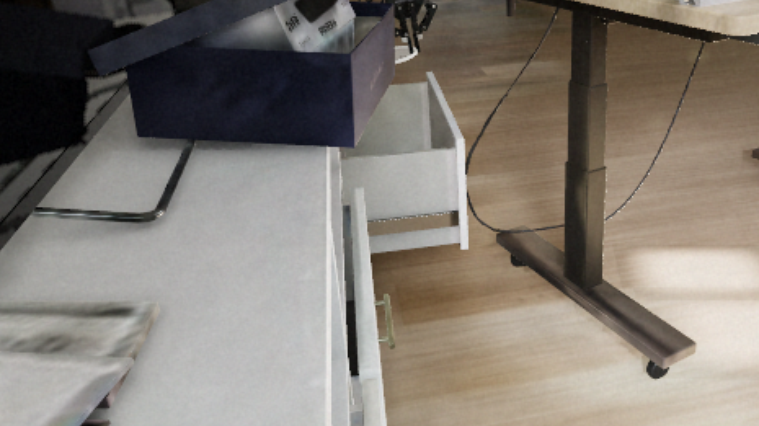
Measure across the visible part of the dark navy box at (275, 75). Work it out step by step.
Real size ≈ 35.8 cm
Edges: (127, 75), (394, 75)
Size in the image = 394 - 127 = 267 px
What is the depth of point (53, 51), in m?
0.72
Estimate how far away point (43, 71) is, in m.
0.69
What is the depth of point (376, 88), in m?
0.96
